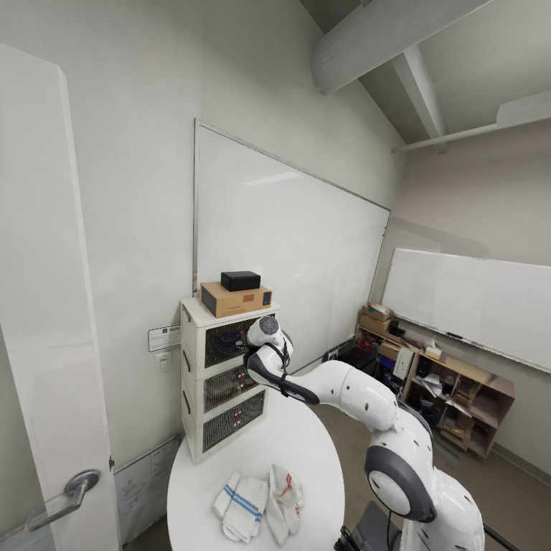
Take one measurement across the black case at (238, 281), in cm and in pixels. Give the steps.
True span ≈ 21.0 cm
Edges: (220, 281), (260, 281)
Span in the image = 260 - 220 = 40 px
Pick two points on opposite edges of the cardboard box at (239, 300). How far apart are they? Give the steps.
True span ≈ 38.4 cm
Edges: (199, 298), (271, 302)
Span in the image = √((271 - 199)² + (302 - 298)²) = 72 px
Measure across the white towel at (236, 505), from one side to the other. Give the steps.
True span ≈ 21.1 cm
Edges: (216, 500), (262, 513)
Span in the image = √((262 - 216)² + (513 - 500)²) = 48 px
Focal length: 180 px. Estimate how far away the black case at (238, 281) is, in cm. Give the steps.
Distance = focal length · true span / span in the image = 180 · 21.0 / 40 = 94.5 cm
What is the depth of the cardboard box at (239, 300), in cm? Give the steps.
Distance = focal length · true span / span in the image = 180 · 38.4 / 72 = 96.0 cm
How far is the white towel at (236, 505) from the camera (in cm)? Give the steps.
Distance = focal length · true span / span in the image = 180 · 21.1 / 48 = 79.1 cm
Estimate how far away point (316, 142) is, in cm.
133.2
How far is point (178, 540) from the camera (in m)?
0.718
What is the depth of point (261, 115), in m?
1.027
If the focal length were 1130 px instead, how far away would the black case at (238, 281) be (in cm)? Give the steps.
Distance = focal length · true span / span in the image = 1130 · 21.0 / 40 = 593.2 cm
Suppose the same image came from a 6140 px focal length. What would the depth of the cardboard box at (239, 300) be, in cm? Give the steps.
Distance = focal length · true span / span in the image = 6140 · 38.4 / 72 = 3274.7 cm
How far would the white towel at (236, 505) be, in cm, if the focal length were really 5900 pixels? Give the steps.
Distance = focal length · true span / span in the image = 5900 · 21.1 / 48 = 2593.5 cm
